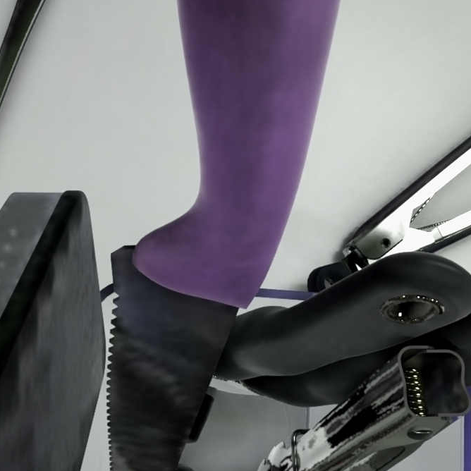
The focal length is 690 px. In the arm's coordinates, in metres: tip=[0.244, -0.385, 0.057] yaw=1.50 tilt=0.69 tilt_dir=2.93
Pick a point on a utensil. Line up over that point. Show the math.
Utensil: pixel (273, 58)
Spot straight below the gripper: (210, 329)
Offset right in the image ≈ 0.001 m
Offset up in the image ≈ 0.038 m
Image right, in the arm's axes = (cos(yaw), sin(yaw)) = (cos(1.50), sin(1.50)) = (0.071, 0.997)
Image up, in the arm's axes = (-sin(yaw), cos(yaw)) = (-0.997, 0.071)
Move = offset right * image right + offset up * image up = 0.001 * (0.071, 0.997) + 0.038 * (-0.997, 0.071) = (-0.038, 0.004) m
Target = tip + move = (0.244, -0.385) + (-0.038, 0.004) = (0.206, -0.381) m
Length of the move = sqrt((-0.038)^2 + 0.004^2) = 0.038 m
Lined up already (within 0.02 m)? 0.038 >= 0.02, so no
